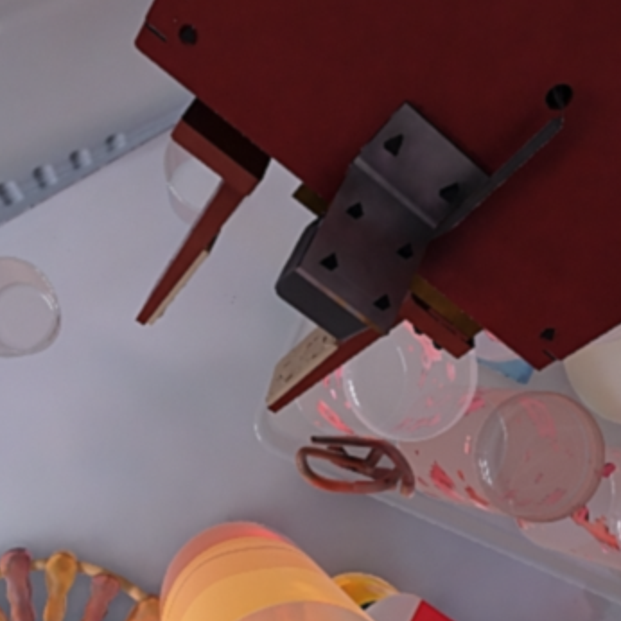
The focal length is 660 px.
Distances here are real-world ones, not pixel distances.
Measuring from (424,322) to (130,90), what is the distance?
0.22 meters

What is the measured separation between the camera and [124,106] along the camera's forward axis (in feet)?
1.14

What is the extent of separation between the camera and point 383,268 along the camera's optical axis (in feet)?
0.53

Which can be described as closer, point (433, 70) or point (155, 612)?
point (433, 70)

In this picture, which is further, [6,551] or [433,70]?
[6,551]

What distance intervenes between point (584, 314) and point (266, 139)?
0.10 meters

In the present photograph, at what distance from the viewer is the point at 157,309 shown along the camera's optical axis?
219 mm

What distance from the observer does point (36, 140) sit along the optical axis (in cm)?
33.2

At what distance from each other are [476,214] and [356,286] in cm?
3.9

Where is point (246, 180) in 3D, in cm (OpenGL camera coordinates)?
(-1.8, 3.3, -18.0)

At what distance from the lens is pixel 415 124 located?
162 mm

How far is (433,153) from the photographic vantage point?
16.5cm

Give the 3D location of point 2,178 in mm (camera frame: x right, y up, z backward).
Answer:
(-163, 68, -344)

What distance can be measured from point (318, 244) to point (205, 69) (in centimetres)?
5.0

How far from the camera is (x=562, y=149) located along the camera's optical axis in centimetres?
16.3

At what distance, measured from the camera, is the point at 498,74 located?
0.512 feet

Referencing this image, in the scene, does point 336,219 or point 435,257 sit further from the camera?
point 435,257

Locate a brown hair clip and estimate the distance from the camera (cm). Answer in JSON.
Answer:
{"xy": [402, 467], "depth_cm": 33.6}
